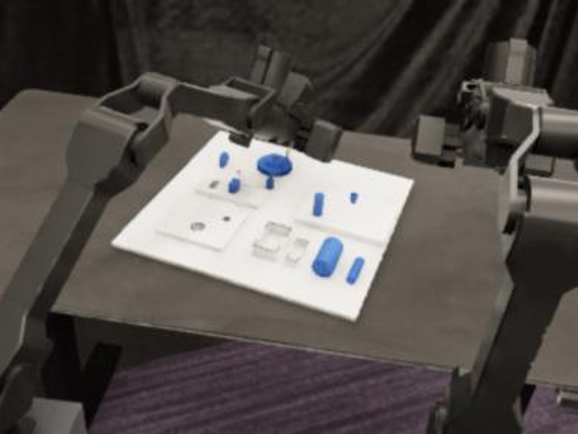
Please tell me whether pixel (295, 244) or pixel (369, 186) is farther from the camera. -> pixel (369, 186)
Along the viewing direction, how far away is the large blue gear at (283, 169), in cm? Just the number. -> 120.6
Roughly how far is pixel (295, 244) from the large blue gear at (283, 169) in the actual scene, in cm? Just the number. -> 21.1
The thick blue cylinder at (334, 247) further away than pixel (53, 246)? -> yes
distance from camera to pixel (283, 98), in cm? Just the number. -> 106.7
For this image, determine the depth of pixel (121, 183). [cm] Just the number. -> 73.0
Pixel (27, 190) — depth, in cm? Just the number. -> 112.9
